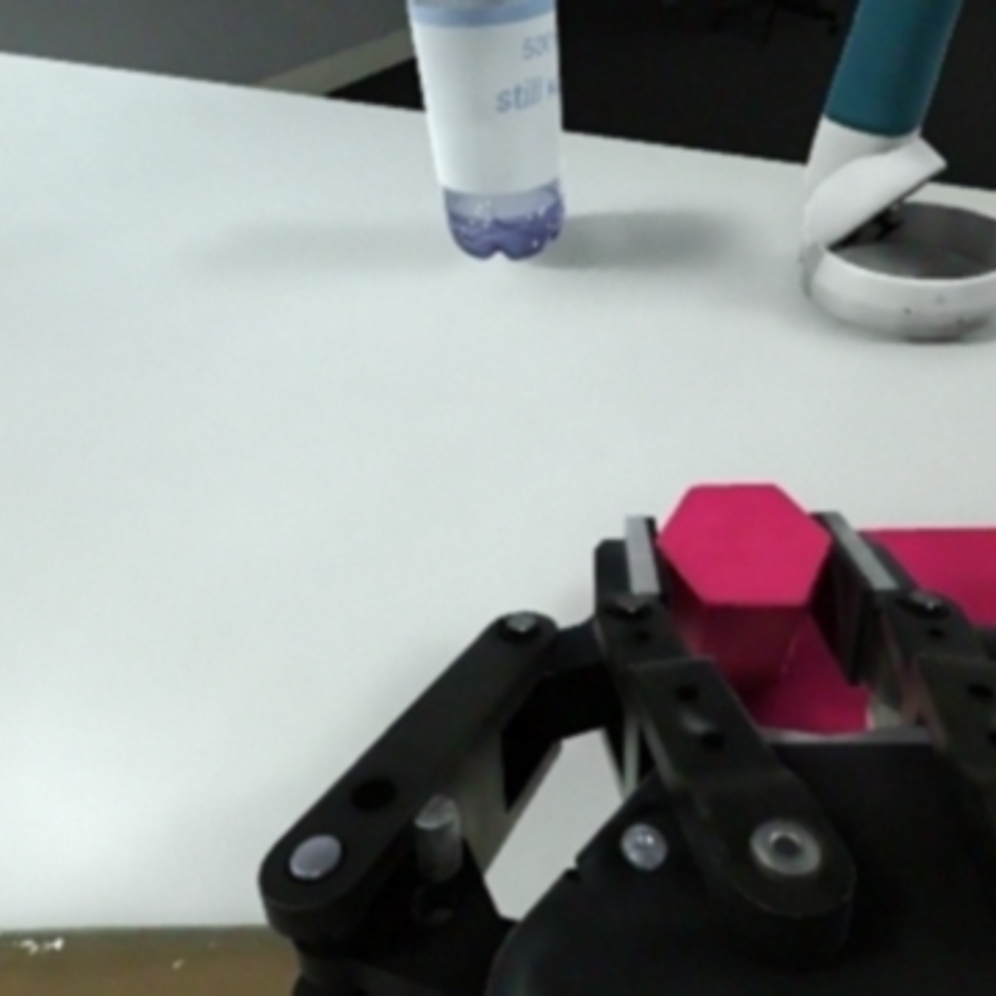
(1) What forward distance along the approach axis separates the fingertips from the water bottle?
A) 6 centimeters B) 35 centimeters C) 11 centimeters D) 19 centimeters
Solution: D)
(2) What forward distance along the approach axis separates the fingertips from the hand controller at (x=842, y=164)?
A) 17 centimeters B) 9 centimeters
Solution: A)
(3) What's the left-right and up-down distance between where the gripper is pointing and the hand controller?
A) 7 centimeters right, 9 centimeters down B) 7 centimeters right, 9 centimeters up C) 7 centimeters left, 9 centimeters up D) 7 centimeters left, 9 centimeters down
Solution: B)
